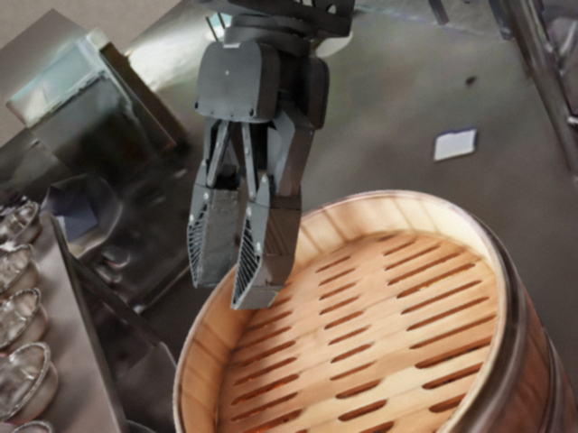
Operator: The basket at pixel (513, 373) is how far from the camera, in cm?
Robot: 28.3 cm
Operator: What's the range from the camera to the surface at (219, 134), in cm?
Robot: 41.4 cm
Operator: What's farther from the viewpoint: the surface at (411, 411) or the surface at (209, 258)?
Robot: the surface at (209, 258)
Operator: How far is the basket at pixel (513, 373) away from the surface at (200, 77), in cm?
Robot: 26.4 cm
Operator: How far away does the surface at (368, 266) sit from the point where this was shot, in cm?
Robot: 41.7 cm
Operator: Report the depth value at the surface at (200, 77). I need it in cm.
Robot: 41.6 cm
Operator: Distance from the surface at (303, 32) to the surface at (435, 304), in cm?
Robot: 18.4 cm
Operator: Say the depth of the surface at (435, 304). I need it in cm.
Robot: 36.6 cm
